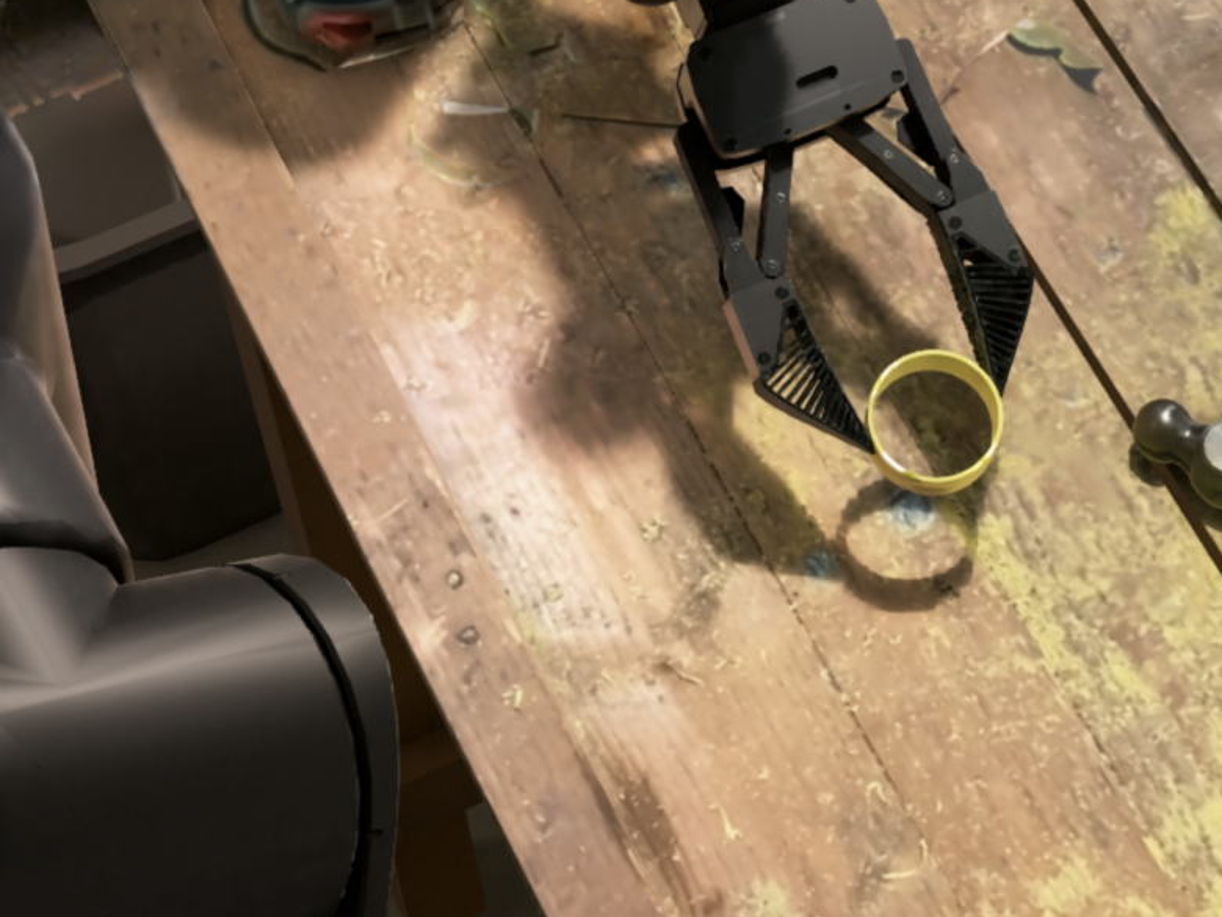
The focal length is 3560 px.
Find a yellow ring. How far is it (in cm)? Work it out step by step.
Position in the image: (914, 482)
Opposite edges: (910, 492), (956, 354)
Size in the image = sqrt((956 - 910)**2 + (492 - 354)**2) = 145 px
Physical size ~ 5.5 cm
Depth = focal length * physical size / size in the image = 3560 * 5.5 / 145 = 135.0 cm
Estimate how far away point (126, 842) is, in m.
0.729
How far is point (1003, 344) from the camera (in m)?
1.354
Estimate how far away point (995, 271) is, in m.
1.364
